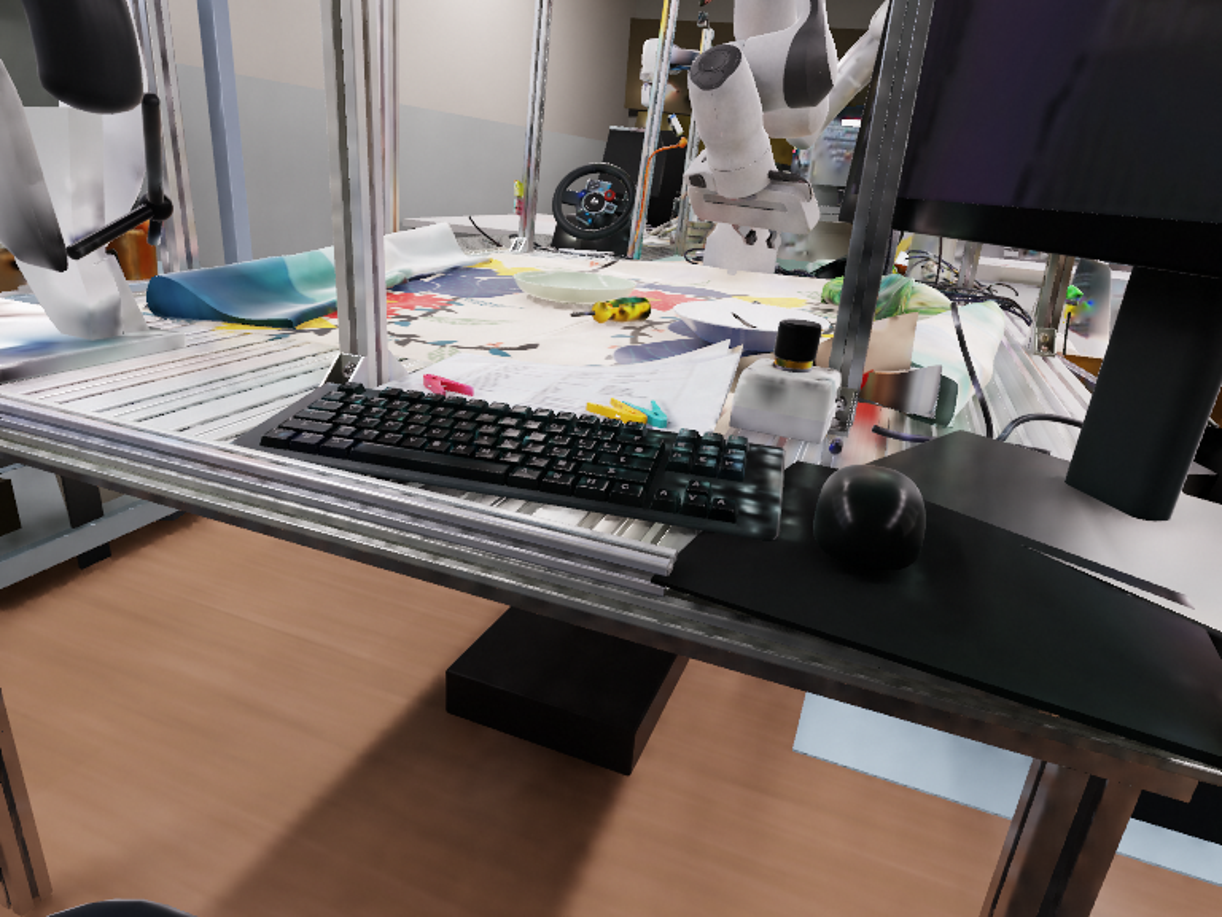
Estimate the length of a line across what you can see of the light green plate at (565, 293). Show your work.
Real size ≈ 18.1 cm
Edge pixels: (518, 287), (634, 287)
Apparent size = 634 − 518 = 116 px
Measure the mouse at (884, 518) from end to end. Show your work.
Real size ≈ 5.8 cm
Edge pixels: (816, 505), (925, 527)
Apparent size = √((925 − 816)² + (527 − 505)²) = 111 px
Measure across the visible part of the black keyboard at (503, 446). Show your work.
Real size ≈ 35.5 cm
Edge pixels: (281, 410), (782, 493)
Apparent size = √((782 − 281)² + (493 − 410)²) = 508 px
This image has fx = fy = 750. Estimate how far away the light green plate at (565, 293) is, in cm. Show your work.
Depth = focal length × real size / apparent size = 750 × 18.1 / 116 = 117.0 cm
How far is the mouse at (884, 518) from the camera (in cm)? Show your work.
Depth = focal length × real size / apparent size = 750 × 5.8 / 111 = 39.2 cm
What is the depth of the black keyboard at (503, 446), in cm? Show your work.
Depth = focal length × real size / apparent size = 750 × 35.5 / 508 = 52.4 cm
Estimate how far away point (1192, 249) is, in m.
0.391
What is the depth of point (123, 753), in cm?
121.8
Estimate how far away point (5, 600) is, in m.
1.587
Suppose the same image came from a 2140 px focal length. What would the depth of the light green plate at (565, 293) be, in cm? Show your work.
Depth = focal length × real size / apparent size = 2140 × 18.1 / 116 = 333.9 cm
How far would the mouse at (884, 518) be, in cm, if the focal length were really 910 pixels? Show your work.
Depth = focal length × real size / apparent size = 910 × 5.8 / 111 = 47.5 cm
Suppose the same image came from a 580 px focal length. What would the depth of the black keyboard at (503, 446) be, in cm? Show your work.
Depth = focal length × real size / apparent size = 580 × 35.5 / 508 = 40.5 cm
